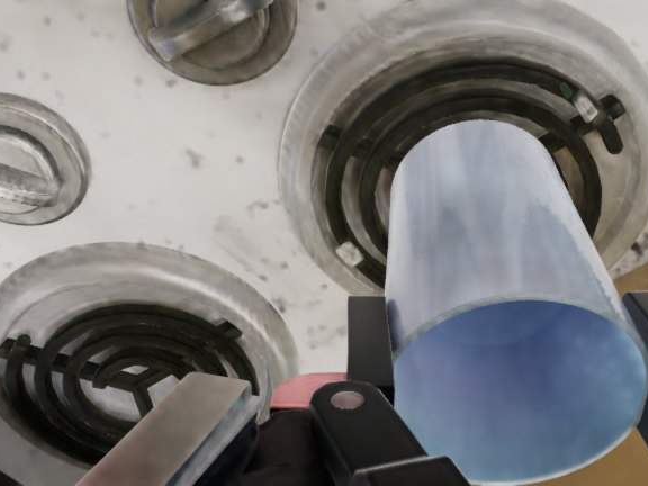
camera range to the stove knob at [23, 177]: 296 mm.
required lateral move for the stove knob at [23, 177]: Left.
